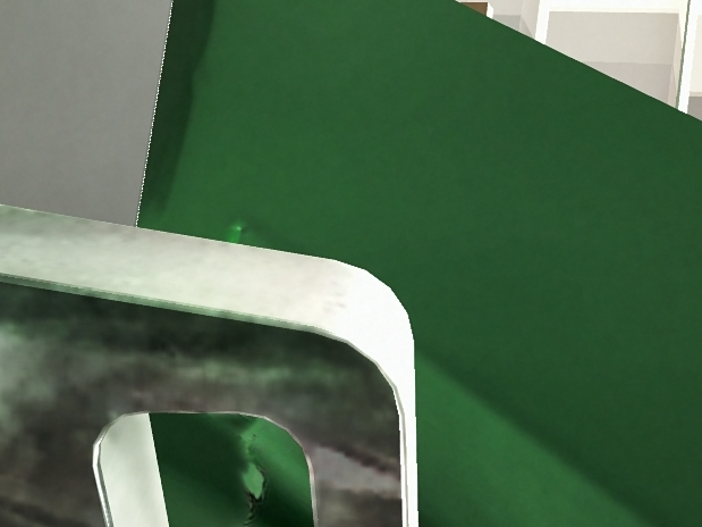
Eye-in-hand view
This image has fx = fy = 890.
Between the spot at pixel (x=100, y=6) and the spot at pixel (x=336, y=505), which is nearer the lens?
the spot at pixel (x=336, y=505)
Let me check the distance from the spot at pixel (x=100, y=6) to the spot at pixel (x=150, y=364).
16.7in
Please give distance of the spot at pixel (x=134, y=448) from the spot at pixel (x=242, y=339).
1.5in
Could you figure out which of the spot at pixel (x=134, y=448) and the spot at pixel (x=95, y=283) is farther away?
the spot at pixel (x=134, y=448)
